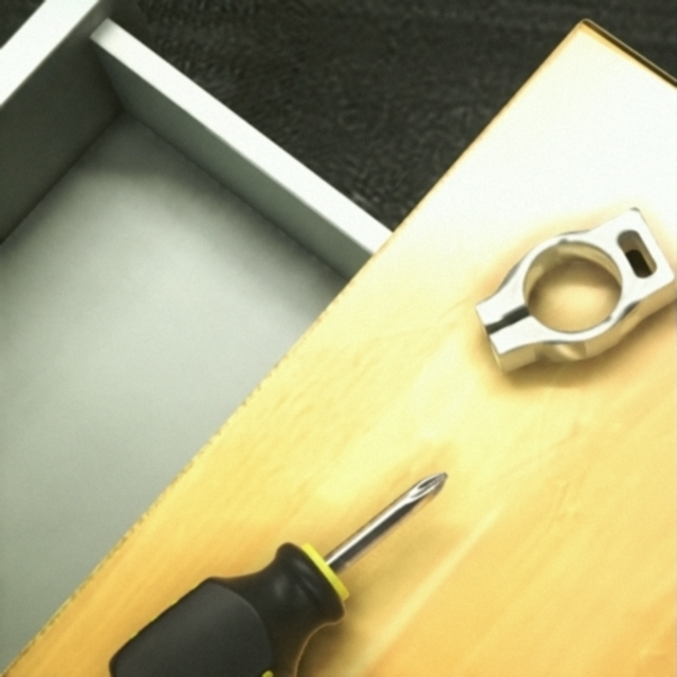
Along the camera's viewing axis, the point at (343, 263) is 882 mm out.
Depth comparison of the silver ring clamp at (639, 302) and the point at (112, 190): the farther is the point at (112, 190).
The point at (596, 217) sits 668 mm from the camera.
From the look of it, the point at (90, 387) is 898 mm from the camera.
